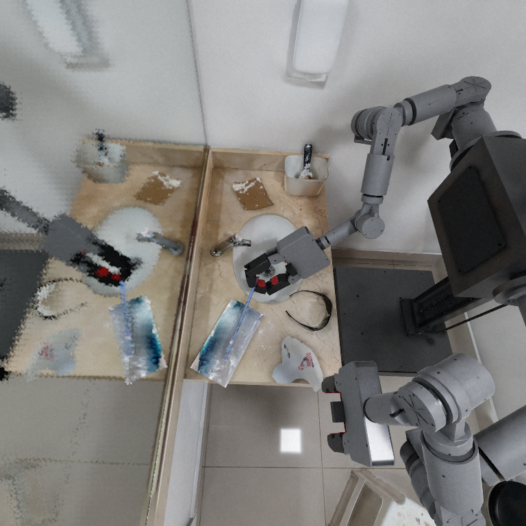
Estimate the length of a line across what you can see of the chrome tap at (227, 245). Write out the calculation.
Real size: about 15.5 cm
Endpoints: (209, 251), (247, 239)
Apparent size = sqrt((247 - 209)^2 + (251 - 239)^2) = 40 px
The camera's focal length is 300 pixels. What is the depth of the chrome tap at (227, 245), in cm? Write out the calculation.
Depth = focal length * real size / apparent size = 300 * 15.5 / 40 = 116.2 cm
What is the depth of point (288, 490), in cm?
145.3
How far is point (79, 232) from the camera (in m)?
0.363
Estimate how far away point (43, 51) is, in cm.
28.9
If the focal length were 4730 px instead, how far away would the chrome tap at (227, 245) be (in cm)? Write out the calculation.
Depth = focal length * real size / apparent size = 4730 * 15.5 / 40 = 1832.9 cm
